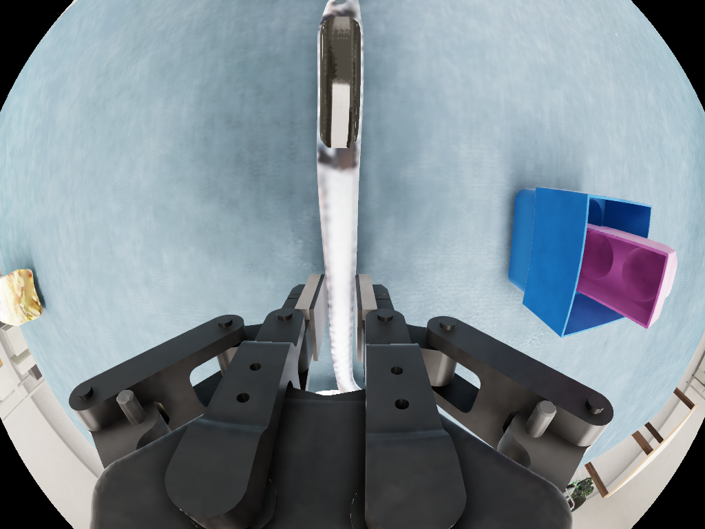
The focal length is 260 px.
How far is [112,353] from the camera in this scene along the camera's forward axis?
0.547 feet

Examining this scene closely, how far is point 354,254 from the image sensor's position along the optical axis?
0.112 metres

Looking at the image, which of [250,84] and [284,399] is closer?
[284,399]

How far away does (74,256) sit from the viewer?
0.451ft

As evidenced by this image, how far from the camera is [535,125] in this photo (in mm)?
112

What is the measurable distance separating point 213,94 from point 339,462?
162 mm

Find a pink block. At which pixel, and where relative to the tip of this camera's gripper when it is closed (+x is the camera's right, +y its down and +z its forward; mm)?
(645,285), offset (154, -5, -44)

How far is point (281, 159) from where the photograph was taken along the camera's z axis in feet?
0.399

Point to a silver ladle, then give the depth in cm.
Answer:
[332, 170], 10.0 cm

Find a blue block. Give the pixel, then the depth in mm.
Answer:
(548, 220), 96 mm

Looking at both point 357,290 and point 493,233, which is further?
point 493,233

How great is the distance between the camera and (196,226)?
13.2 cm

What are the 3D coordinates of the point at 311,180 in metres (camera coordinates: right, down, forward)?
(-0.020, -0.041, 0.125)

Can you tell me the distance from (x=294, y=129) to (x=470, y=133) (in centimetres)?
9.0

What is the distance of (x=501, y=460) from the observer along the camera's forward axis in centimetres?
3.1

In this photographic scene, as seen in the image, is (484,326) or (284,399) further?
(484,326)

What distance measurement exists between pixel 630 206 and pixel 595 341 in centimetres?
14.6

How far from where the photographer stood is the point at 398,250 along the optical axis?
0.446 ft

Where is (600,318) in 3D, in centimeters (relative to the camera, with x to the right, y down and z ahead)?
(12.8, 2.8, 9.2)

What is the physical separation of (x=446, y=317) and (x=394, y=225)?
0.215ft
